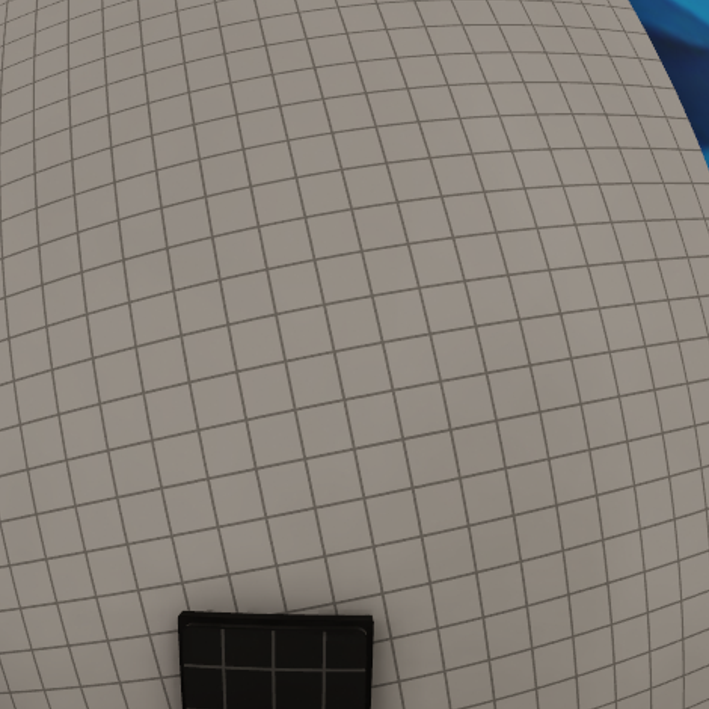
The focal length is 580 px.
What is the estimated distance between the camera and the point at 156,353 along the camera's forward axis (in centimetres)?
9.2

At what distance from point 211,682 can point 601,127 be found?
12.5cm

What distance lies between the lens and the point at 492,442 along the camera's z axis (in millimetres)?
92

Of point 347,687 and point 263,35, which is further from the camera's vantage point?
point 263,35

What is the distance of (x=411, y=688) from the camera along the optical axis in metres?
0.084

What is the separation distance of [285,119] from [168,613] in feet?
0.292

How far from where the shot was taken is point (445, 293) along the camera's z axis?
96 mm

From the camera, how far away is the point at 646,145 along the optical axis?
0.105m

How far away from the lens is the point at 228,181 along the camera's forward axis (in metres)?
0.098

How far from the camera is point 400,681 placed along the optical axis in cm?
8.4

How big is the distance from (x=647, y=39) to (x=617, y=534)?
11.1 cm

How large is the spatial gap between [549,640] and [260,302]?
0.076 m

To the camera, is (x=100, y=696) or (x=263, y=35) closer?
(x=100, y=696)

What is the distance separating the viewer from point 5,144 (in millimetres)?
98

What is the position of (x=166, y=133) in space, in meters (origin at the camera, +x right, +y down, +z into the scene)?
(-0.034, -0.042, 0.099)

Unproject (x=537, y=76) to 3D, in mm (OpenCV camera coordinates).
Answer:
(37, -58, 106)

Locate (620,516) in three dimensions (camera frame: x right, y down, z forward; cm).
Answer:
(4.8, 2.7, 9.1)

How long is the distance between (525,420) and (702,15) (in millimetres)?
129

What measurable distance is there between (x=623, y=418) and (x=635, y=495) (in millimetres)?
14

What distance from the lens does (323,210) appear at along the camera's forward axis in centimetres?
9.8
